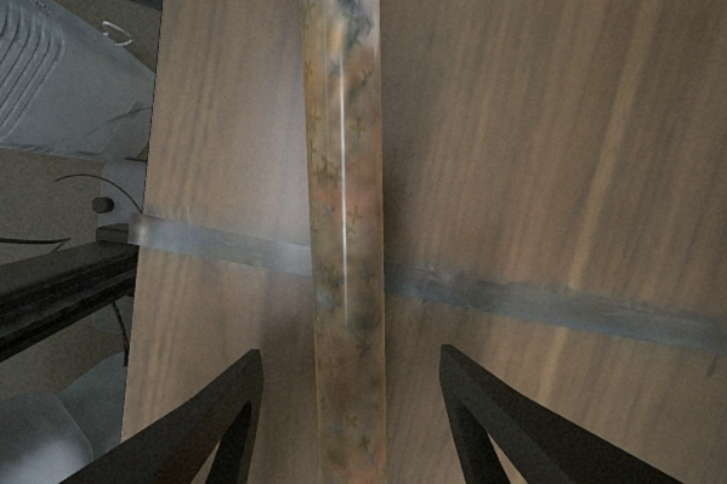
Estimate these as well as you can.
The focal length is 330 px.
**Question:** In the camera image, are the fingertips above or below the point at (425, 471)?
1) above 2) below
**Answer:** 1

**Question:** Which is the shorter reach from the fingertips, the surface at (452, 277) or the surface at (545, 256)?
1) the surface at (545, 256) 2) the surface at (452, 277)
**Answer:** 2

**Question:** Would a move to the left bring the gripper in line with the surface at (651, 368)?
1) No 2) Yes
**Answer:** 1

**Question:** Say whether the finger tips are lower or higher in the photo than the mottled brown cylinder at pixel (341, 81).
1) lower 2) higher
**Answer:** 1

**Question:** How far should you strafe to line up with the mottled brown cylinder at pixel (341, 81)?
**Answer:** left 3 mm

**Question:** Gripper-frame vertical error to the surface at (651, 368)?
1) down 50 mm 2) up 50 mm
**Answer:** 1

